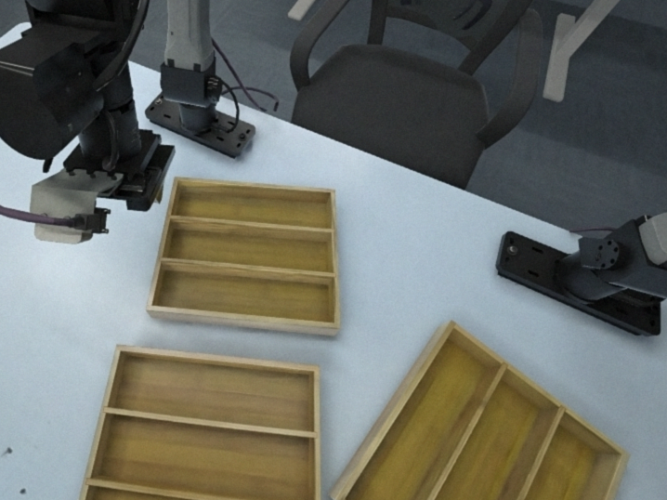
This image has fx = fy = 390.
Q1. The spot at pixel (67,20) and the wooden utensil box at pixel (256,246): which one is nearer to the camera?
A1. The spot at pixel (67,20), I think.

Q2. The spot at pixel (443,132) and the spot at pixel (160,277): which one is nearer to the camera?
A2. The spot at pixel (160,277), I think.

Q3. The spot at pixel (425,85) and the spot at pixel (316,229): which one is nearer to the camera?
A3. The spot at pixel (316,229), I think.

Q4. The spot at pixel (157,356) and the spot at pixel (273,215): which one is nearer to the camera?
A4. The spot at pixel (157,356), I think.

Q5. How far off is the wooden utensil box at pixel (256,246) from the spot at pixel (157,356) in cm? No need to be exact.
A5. About 21 centimetres.

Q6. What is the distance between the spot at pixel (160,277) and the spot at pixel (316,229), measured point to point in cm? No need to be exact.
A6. Roughly 23 centimetres.

